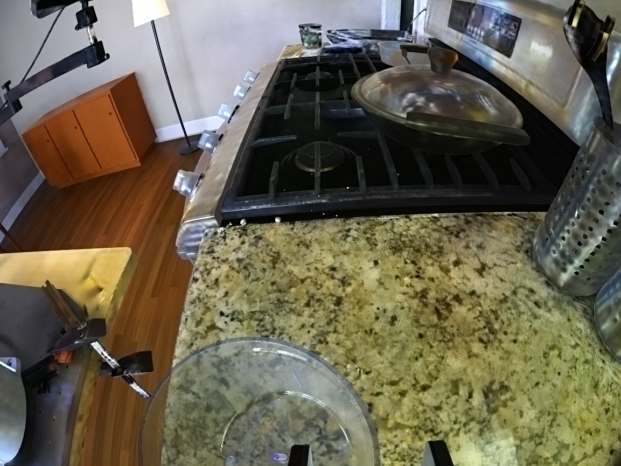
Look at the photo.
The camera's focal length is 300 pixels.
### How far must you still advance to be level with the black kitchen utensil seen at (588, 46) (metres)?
0.151 meters

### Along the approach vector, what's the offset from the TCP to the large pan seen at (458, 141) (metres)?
0.291 meters

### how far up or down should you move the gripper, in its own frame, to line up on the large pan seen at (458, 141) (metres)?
0.154 meters up

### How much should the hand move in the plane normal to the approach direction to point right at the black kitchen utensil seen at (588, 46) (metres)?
0.243 meters to the right / 0.261 meters up

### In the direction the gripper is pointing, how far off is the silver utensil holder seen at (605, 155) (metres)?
0.131 meters

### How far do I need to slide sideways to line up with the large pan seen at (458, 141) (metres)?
0.135 meters to the right

